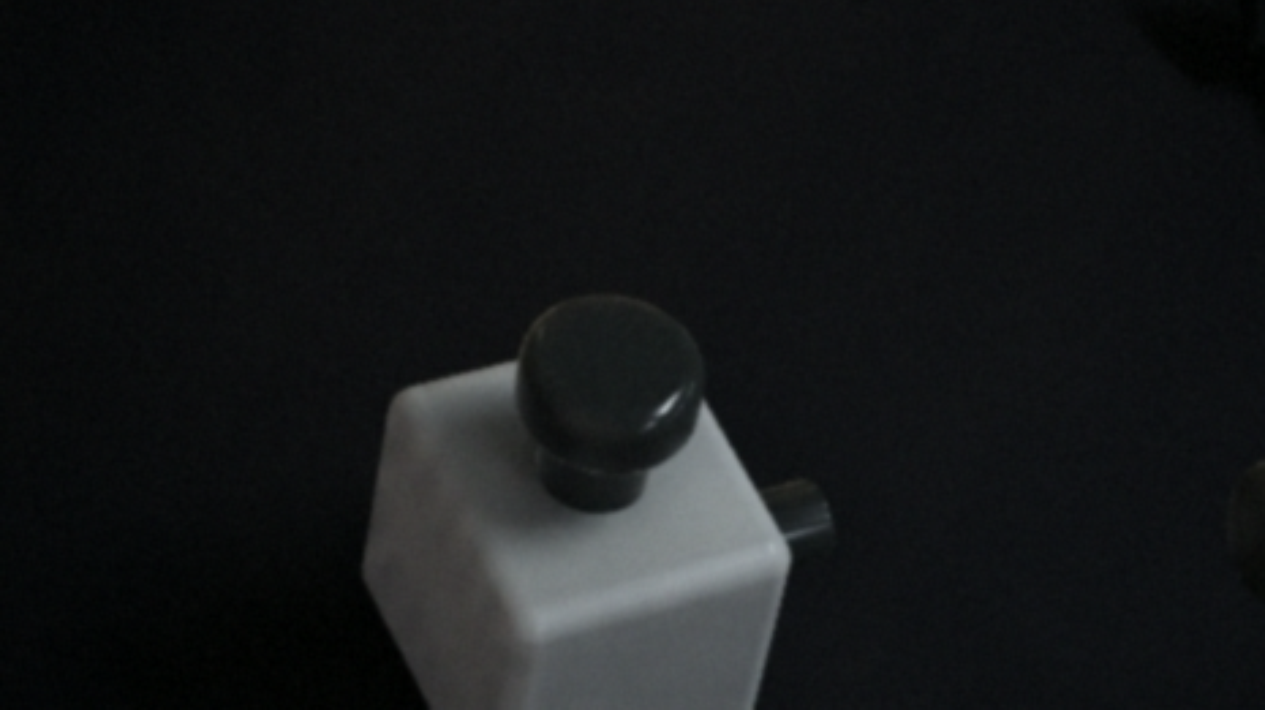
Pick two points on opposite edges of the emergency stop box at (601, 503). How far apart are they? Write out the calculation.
Actual size ≈ 10.7 cm
Endpoints: (373, 503), (826, 503)
Size in pixels = 826 - 373 = 453 px
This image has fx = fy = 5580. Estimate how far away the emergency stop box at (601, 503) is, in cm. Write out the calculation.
Distance = focal length · actual size / size in pixels = 5580 · 10.7 / 453 = 131.8 cm
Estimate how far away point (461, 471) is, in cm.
126.5
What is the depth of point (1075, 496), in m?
1.402
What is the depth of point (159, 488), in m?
1.360
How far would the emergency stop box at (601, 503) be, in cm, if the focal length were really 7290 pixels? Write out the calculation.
Distance = focal length · actual size / size in pixels = 7290 · 10.7 / 453 = 172.2 cm
